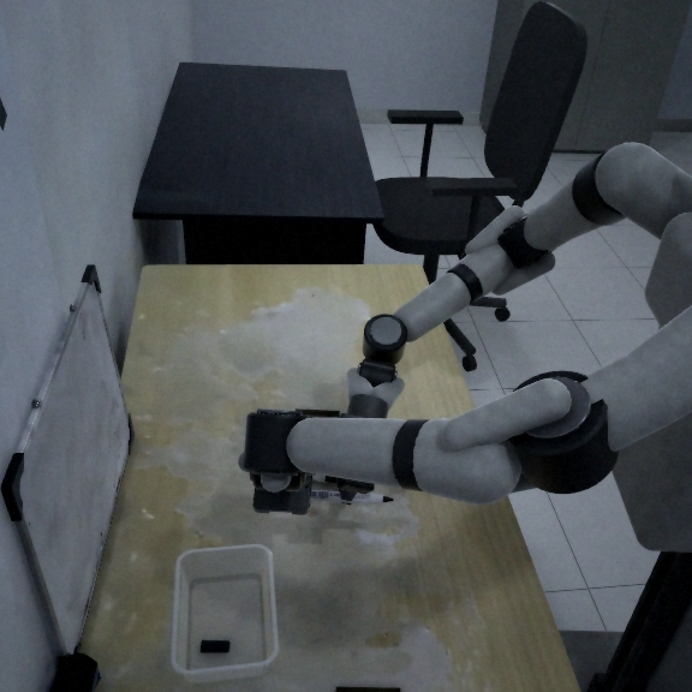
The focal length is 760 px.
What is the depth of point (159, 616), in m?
0.936
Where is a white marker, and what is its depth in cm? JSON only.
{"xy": [373, 499], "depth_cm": 99.9}
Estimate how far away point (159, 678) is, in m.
0.873
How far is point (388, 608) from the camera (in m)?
0.973
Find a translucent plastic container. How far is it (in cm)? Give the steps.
Location: (228, 597)
Endpoints: (217, 547), (226, 681)
Span in the image = √((226 − 217)² + (681 − 547)²) = 134 px
Physical span ≈ 16.5 cm
Depth = focal length × physical span / span in the image = 760 × 16.5 / 134 = 93.6 cm
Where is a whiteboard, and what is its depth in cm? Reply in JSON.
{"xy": [78, 424], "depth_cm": 92.0}
